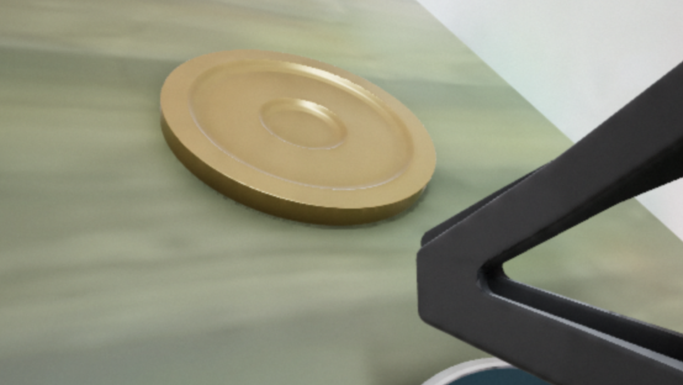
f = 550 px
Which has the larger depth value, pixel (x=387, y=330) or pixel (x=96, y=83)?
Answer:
pixel (x=96, y=83)
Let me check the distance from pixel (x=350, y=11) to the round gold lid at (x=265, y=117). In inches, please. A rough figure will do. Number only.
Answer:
7
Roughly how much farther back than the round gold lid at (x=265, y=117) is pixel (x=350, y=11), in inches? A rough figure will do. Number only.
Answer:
6
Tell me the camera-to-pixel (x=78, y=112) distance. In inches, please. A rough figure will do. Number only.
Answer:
8
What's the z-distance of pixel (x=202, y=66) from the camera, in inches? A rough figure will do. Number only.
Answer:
9
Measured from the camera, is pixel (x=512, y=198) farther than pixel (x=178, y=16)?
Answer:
Nope
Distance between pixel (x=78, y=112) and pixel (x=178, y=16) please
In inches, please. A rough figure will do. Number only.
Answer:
4
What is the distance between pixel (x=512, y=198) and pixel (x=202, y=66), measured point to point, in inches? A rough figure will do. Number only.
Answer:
7
